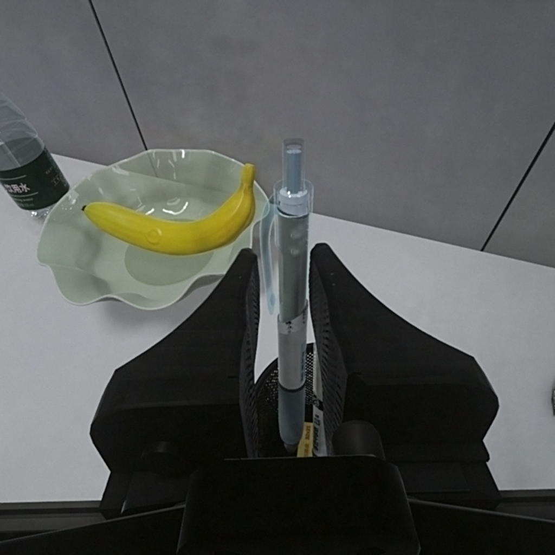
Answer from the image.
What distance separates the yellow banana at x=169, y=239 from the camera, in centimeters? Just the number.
36.0
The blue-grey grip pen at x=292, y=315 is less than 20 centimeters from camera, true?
Yes
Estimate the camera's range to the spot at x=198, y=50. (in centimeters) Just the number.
33.0
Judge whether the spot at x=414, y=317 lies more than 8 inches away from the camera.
Yes
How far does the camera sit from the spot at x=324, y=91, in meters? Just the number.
0.315
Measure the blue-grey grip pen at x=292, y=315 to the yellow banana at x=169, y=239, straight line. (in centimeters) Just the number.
26.6
